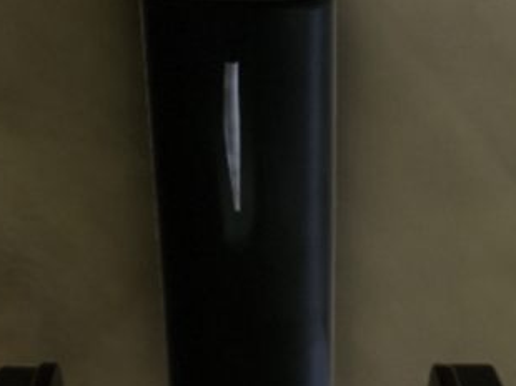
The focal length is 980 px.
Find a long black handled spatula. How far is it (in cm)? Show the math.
Pixel: (205, 98)
Endpoints: (151, 169), (335, 166)
Apparent span = sqrt((335 - 151)^2 + (169 - 166)^2) = 184 px
Real span ≈ 2.6 cm
Depth = focal length * real span / apparent span = 980 * 2.6 / 184 = 13.8 cm
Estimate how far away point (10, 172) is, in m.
0.166
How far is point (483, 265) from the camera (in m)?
0.154
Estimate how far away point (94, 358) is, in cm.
18.4
